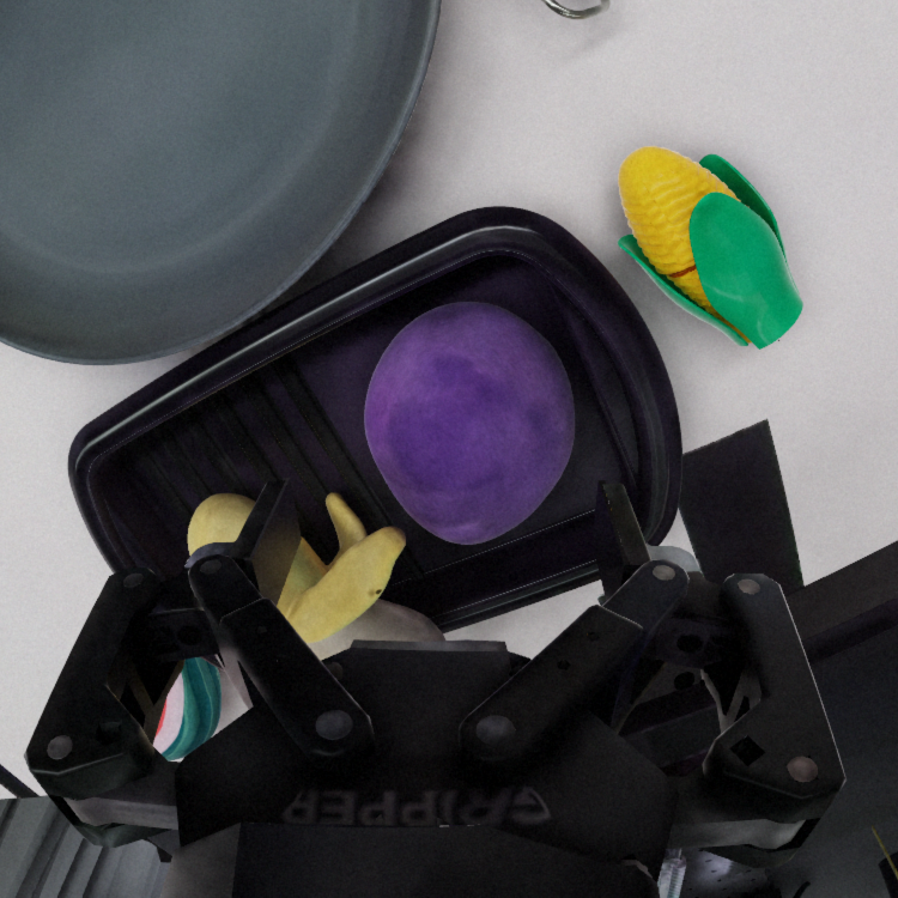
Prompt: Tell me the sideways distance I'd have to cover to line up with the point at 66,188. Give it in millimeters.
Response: 156 millimeters to the left

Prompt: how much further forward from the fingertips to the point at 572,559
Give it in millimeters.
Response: 40 millimeters

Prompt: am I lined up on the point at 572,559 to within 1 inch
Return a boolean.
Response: False

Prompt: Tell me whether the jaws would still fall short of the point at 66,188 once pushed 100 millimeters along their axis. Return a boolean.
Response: False

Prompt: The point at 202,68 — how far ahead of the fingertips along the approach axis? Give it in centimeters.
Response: 6.4 centimeters

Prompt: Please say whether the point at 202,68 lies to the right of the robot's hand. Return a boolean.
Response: False

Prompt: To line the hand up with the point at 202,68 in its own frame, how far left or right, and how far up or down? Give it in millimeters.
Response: 90 millimeters to the left / 133 millimeters up

